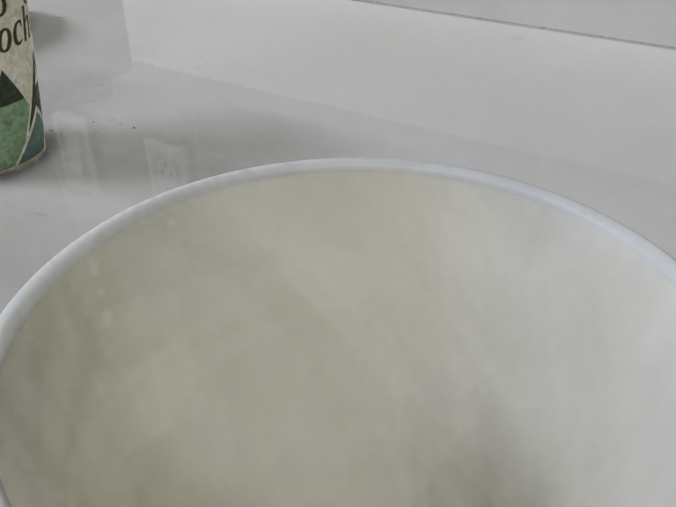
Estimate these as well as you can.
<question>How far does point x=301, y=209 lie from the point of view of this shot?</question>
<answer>12.6 centimetres</answer>
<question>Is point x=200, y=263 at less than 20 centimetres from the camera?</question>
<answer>Yes</answer>
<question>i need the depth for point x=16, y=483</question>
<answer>7.8 centimetres</answer>
